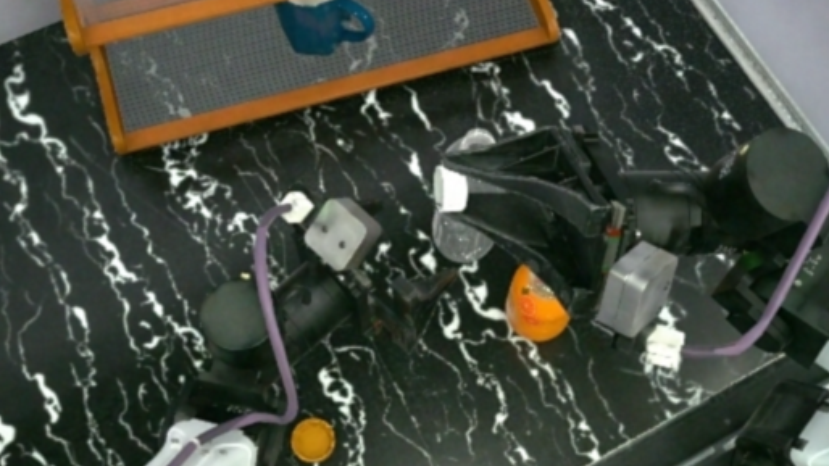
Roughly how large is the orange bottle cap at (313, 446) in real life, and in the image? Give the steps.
True size ≈ 4.1 cm
Edges: (313, 419), (313, 462)
Size in the image = 462 - 419 = 43 px
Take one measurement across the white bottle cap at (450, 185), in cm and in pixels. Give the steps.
True size ≈ 2.6 cm
Edges: (450, 170), (450, 211)
Size in the image = 211 - 170 = 41 px
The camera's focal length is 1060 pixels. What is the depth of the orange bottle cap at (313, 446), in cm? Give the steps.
Distance = focal length * true size / size in the image = 1060 * 4.1 / 43 = 101.1 cm
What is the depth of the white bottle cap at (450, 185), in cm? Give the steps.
Distance = focal length * true size / size in the image = 1060 * 2.6 / 41 = 67.2 cm
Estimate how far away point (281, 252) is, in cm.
109.4
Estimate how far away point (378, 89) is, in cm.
117.6
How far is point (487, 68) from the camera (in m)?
1.19
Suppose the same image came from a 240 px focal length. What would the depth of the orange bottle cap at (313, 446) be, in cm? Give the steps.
Distance = focal length * true size / size in the image = 240 * 4.1 / 43 = 22.9 cm
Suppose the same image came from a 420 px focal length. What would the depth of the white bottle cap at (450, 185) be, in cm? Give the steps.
Distance = focal length * true size / size in the image = 420 * 2.6 / 41 = 26.6 cm
